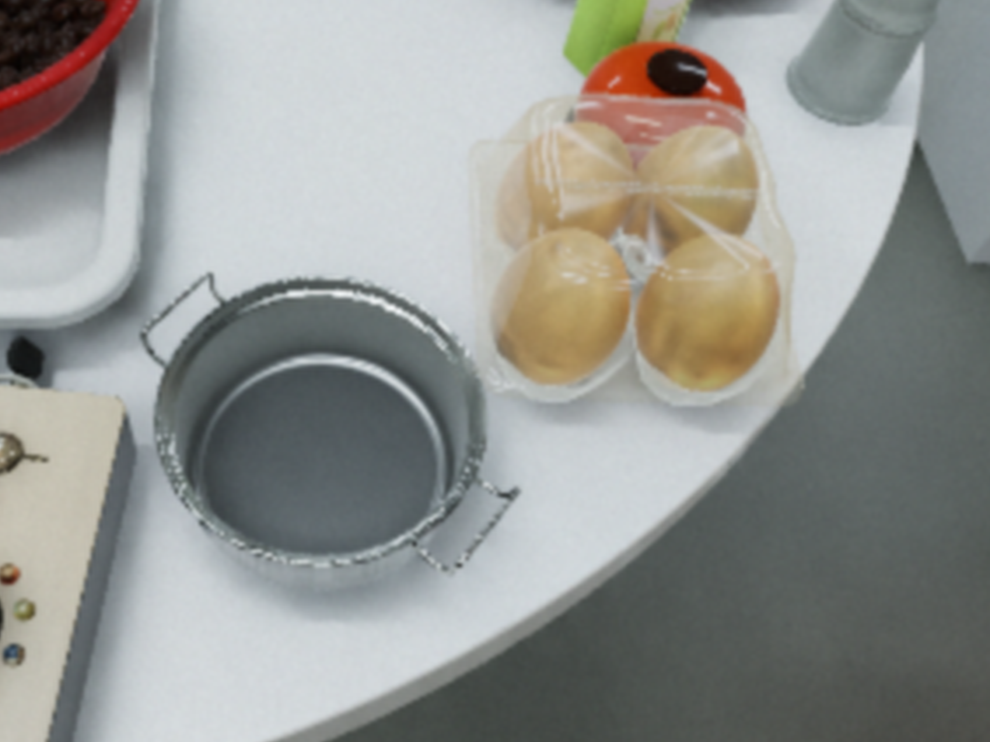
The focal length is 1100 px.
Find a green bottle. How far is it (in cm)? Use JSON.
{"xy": [613, 8], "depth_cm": 43.2}
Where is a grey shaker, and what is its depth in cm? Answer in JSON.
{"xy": [820, 75], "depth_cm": 45.3}
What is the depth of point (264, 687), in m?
0.322
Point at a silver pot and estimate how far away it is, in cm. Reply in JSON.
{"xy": [341, 376], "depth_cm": 37.9}
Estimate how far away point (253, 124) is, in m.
0.442
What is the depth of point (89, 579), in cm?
30.9
